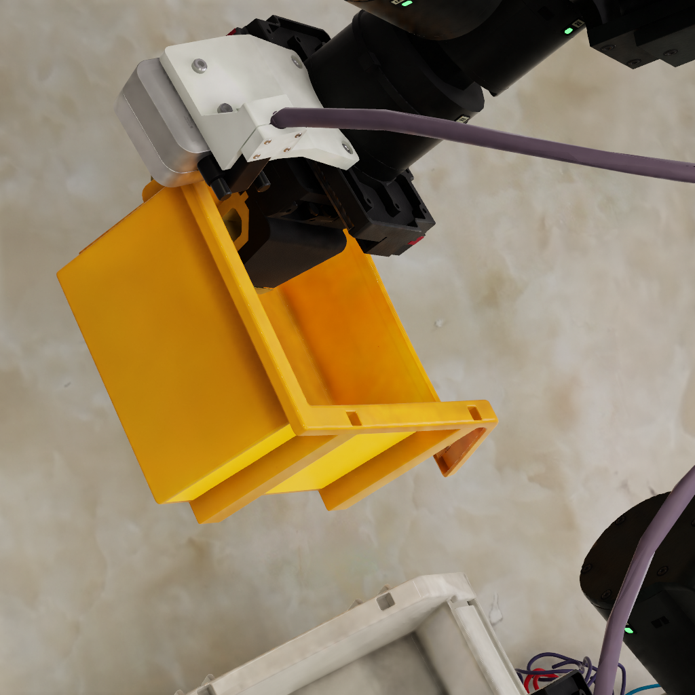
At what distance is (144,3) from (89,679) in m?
0.357

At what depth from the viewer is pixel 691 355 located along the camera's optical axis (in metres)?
1.308

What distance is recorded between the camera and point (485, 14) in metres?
0.872

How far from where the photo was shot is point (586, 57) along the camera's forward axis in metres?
1.349

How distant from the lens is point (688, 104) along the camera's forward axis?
1358 mm

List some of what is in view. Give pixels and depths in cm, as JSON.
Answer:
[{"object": "purple cable", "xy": [570, 660], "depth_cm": 121.1}, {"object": "orange bin", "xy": [271, 397], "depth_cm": 88.8}]

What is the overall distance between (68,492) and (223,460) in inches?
11.85

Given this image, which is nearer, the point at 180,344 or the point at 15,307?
the point at 180,344

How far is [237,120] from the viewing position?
86.1 cm

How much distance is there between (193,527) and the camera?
1199mm

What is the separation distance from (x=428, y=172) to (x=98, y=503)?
258 mm

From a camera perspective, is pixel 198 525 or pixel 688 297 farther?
pixel 688 297

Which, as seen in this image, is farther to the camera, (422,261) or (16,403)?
(422,261)

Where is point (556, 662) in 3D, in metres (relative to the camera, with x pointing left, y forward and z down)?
(-0.104, 1.230, 0.157)

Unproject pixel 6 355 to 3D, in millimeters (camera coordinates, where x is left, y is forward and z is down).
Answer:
(166, 1200, 4)

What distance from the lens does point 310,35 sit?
3.244 ft

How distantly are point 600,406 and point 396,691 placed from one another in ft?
0.763

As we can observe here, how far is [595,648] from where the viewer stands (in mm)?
1239
